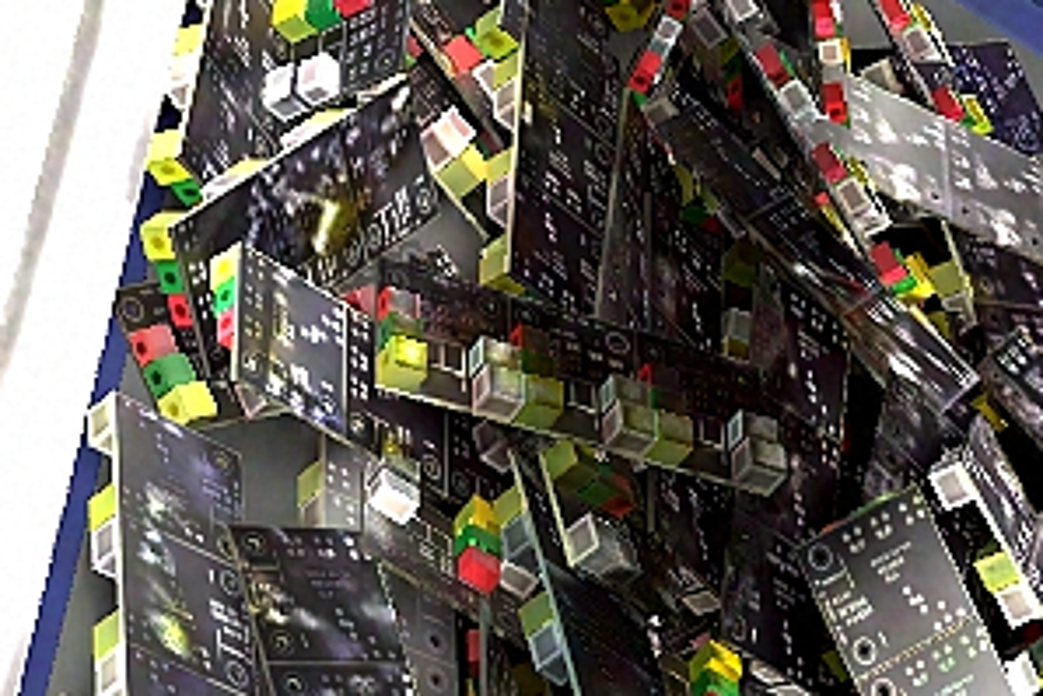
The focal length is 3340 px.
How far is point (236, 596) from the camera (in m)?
0.762
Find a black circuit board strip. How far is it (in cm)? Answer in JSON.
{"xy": [957, 687], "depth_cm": 81.5}
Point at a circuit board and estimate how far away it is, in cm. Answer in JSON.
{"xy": [887, 596], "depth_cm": 81.3}
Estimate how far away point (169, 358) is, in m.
0.792
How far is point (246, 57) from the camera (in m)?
0.852
